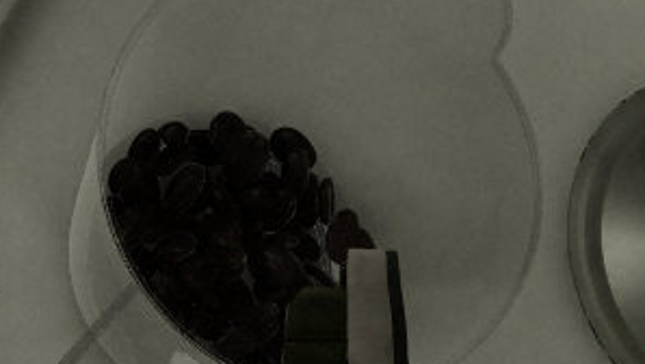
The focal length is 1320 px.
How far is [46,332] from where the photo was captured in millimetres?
287

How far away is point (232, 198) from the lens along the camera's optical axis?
30.1cm

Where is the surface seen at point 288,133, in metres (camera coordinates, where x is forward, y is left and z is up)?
(0.303, 0.008, 0.011)

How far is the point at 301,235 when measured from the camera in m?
0.30

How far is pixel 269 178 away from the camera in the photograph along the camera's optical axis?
0.31 metres

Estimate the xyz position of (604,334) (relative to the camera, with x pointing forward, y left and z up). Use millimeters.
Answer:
(330, -71, -38)

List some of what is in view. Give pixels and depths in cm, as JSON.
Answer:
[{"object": "coffee bean", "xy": [254, 144], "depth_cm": 29.3}]

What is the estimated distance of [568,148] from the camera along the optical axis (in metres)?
0.34

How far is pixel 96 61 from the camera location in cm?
30.7

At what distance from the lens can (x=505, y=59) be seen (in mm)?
344

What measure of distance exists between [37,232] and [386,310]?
0.16m

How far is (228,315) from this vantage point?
0.29 metres
